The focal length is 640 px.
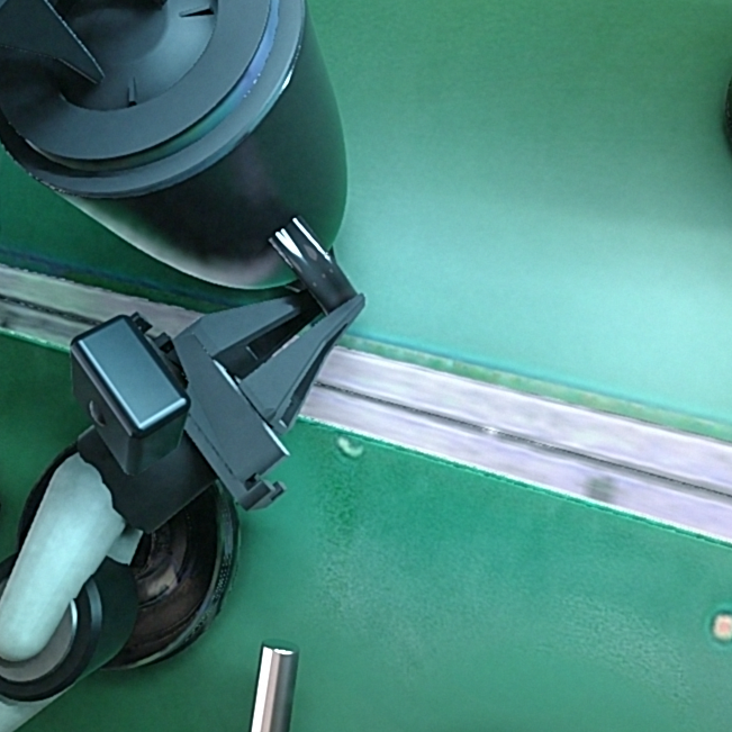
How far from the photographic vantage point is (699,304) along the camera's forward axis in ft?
1.19

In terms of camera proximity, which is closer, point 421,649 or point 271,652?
point 271,652

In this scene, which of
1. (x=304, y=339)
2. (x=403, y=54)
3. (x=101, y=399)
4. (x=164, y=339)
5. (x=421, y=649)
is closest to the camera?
(x=101, y=399)

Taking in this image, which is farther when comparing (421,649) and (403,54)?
(403,54)

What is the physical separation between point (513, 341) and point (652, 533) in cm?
11.5

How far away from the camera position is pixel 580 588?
34.9cm

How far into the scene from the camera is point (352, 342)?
383 mm

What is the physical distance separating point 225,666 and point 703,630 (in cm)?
23.9

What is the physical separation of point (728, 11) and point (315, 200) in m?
0.30

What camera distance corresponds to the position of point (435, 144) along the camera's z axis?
39.7 centimetres

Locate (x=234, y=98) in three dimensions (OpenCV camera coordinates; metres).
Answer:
(-0.044, -0.088, 0.197)

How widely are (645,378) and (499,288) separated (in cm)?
8.8

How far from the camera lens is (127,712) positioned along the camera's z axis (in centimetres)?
36.6

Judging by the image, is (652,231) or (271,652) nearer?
(271,652)

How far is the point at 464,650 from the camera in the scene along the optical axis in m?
0.35

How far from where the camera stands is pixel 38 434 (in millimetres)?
399

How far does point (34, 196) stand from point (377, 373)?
0.933 feet

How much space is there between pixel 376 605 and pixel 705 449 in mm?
185

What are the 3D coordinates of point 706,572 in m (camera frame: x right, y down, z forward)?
(0.161, 0.096, 0.344)

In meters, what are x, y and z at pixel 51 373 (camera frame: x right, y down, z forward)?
(-0.210, 0.005, 0.405)

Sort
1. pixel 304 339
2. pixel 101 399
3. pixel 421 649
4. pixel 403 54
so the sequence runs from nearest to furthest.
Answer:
pixel 101 399, pixel 304 339, pixel 421 649, pixel 403 54

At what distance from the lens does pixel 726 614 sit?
0.34 m

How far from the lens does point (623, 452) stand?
0.35 metres
